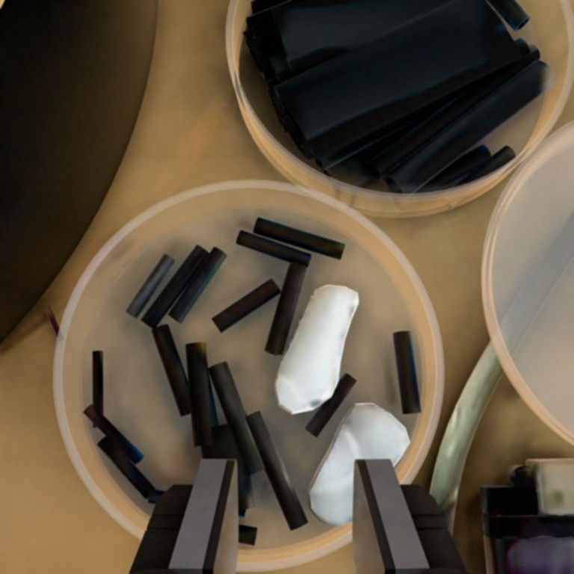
What distance is the short black sleeve at column 412, row 400 from the camera at?

16.8cm

Tell me the distance between the camera and the small white chunk at column 317, row 367.

16.7cm

What's the camera's distance to the spot at pixel column 477, row 93?

18.2cm

Is the spot at pixel column 59, row 72 more than 7cm from where the picture was taken? Yes or no?

yes

Could you estimate how far the spot at pixel column 313, row 501 is from the camera?

15.9cm

If you measured straight from the small white chunk at column 317, row 367 to the short black sleeve at column 412, row 400 with a ruler, what would you get?

2.5cm

Depth of the spot at pixel column 15, row 344 from the viewer?

17.9cm

